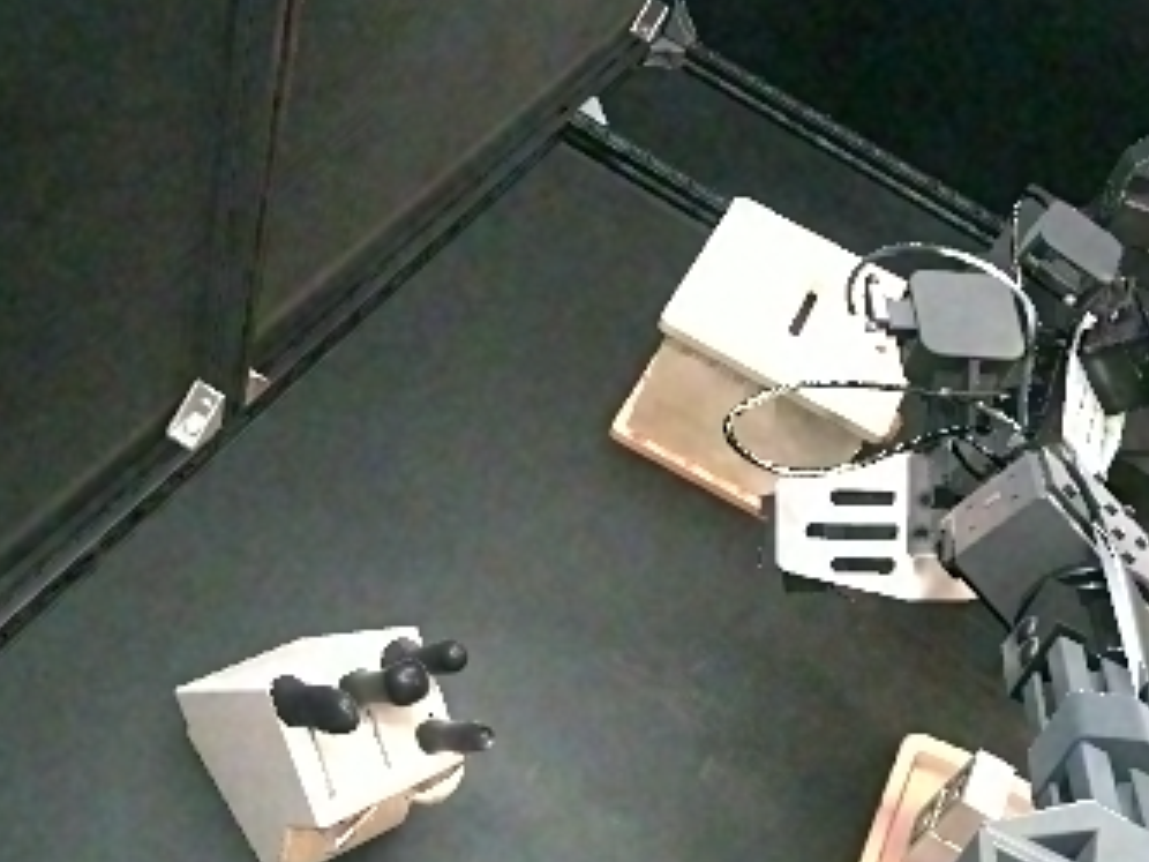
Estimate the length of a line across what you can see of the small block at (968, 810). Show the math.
Actual size ≈ 5.0 cm
Edges: (952, 843), (994, 758)
Size in pixels = √((994 - 952)² + (843 - 758)²) = 95 px
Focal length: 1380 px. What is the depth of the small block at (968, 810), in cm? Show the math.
Distance from the camera = focal length · actual size / size in pixels = 1380 · 5.0 / 95 = 72.6 cm
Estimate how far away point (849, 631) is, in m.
0.850
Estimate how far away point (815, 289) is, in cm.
87.7
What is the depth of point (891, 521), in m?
0.610
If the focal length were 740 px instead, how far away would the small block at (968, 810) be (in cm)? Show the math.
Distance from the camera = focal length · actual size / size in pixels = 740 · 5.0 / 95 = 38.9 cm
